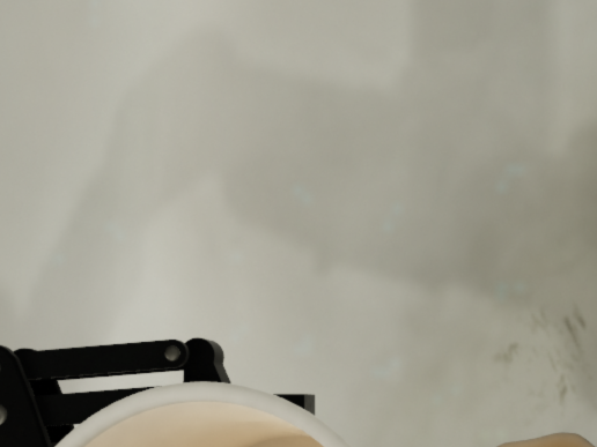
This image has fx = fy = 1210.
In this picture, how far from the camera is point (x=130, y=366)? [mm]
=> Roughly 269 millimetres from the viewpoint.
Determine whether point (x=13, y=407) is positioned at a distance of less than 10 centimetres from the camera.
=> No.
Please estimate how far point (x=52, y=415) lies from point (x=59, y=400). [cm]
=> Around 0.4 centimetres, point to point.
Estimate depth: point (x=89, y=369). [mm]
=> Roughly 270 millimetres from the viewpoint.
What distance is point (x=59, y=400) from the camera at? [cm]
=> 27.0 centimetres from the camera.
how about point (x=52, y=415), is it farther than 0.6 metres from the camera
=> No.
